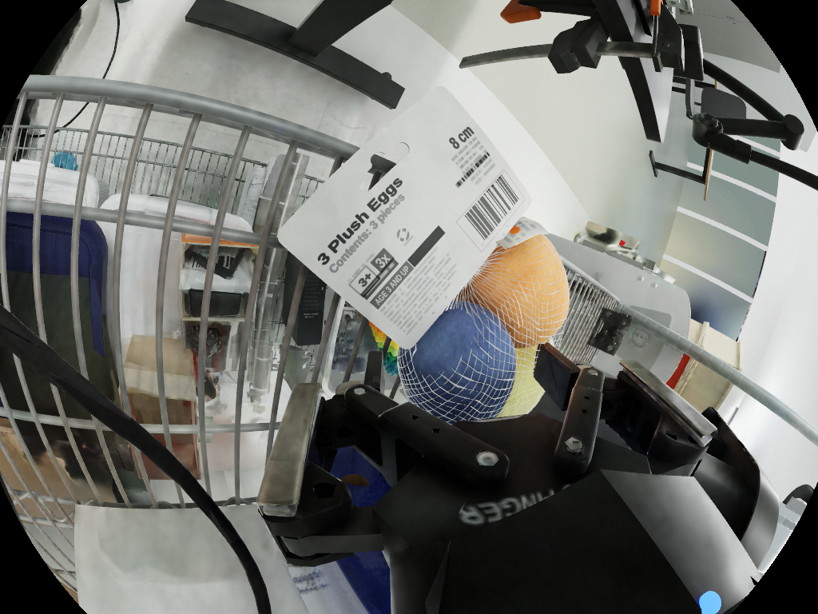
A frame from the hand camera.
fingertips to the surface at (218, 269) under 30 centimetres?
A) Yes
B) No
B
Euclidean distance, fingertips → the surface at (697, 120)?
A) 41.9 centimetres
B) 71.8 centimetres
A
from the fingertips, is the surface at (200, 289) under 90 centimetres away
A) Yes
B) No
A
